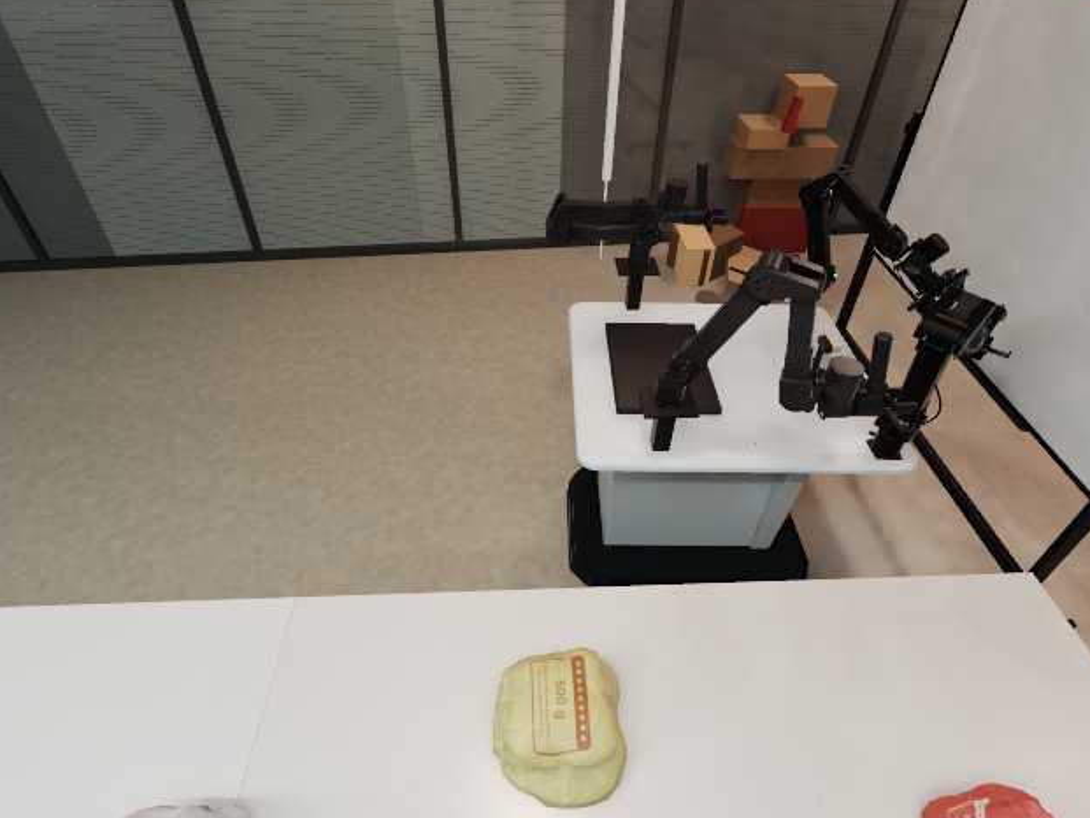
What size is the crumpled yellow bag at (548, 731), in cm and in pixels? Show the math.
True span ≈ 19.4 cm
Endpoints: (493, 738), (619, 723)
Span in the image = √((619 − 493)² + (738 − 723)²) = 127 px
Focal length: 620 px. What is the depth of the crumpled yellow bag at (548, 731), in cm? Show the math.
Depth = focal length × true span ÷ span in the image = 620 × 19.4 ÷ 127 = 94.7 cm
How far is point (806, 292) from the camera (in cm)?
104.3
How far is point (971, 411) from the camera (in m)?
2.66
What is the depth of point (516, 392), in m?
2.72
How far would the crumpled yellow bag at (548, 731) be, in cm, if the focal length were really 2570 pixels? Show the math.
Depth = focal length × true span ÷ span in the image = 2570 × 19.4 ÷ 127 = 392.6 cm
